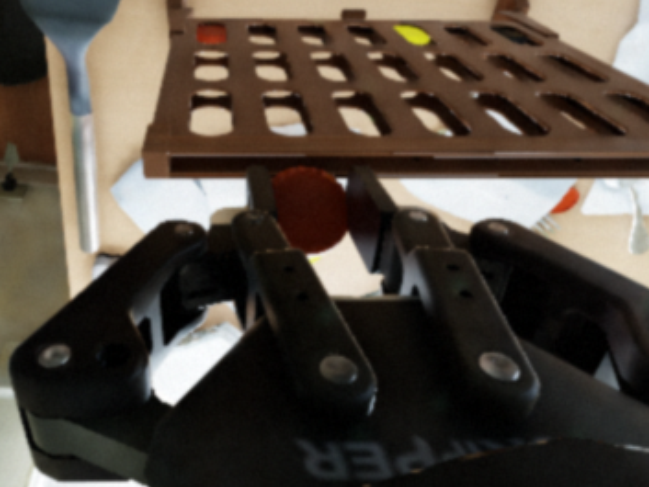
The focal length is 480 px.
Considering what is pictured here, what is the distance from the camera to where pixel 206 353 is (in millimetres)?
591

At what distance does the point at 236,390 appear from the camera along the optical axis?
0.256 ft

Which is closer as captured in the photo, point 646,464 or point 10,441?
point 646,464

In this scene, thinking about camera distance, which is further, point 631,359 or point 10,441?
point 10,441

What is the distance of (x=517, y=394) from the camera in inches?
3.09

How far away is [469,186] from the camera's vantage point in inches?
20.47

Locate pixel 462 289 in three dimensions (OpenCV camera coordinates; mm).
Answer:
(25, 9, 99)

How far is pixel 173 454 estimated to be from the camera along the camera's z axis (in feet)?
0.218

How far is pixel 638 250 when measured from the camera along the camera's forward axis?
0.638 metres

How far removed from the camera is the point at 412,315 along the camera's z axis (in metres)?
0.101

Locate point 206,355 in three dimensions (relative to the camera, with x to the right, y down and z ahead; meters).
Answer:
(-0.153, 0.142, 0.595)

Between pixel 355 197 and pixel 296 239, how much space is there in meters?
0.025

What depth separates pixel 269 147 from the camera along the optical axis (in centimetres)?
18.4

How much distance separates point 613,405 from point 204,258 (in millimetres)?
82

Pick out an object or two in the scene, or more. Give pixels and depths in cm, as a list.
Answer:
- brown game rack (633,116): 24.9 cm
- spoon (635,247): 63.3 cm

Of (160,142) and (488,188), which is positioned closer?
(160,142)

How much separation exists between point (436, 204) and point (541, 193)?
0.100m

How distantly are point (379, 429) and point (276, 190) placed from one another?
11.0 cm
